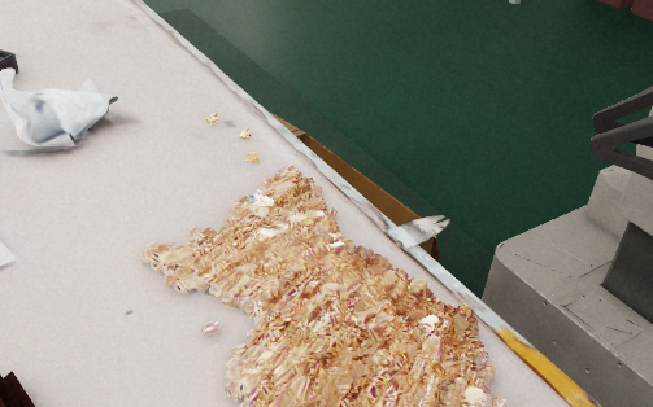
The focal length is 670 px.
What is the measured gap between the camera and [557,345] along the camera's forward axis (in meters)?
1.26

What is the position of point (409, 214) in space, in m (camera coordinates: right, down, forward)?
(0.175, 0.023, 1.407)

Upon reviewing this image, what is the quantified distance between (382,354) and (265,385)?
0.275 ft

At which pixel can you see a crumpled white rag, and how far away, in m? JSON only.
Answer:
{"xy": [65, 126], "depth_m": 0.653}

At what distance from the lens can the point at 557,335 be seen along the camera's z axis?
1.25 m

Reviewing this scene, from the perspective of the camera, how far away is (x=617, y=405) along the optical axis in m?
1.17

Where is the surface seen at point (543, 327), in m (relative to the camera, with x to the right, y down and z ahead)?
(0.416, 0.238, 1.276)

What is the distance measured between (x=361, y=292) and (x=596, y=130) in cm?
21.5

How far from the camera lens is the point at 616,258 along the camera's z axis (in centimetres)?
124.1

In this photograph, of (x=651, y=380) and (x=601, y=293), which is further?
(x=601, y=293)

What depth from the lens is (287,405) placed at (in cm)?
42.5

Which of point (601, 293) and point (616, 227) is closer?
point (601, 293)

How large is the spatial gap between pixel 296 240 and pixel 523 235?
3.141 ft

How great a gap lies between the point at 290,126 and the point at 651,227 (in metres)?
0.86

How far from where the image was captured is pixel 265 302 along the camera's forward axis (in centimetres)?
50.1

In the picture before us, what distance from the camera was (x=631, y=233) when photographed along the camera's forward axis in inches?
47.08

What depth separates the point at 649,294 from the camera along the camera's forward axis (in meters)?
1.20

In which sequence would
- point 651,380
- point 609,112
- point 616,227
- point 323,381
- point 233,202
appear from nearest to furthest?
point 323,381 → point 609,112 → point 233,202 → point 651,380 → point 616,227
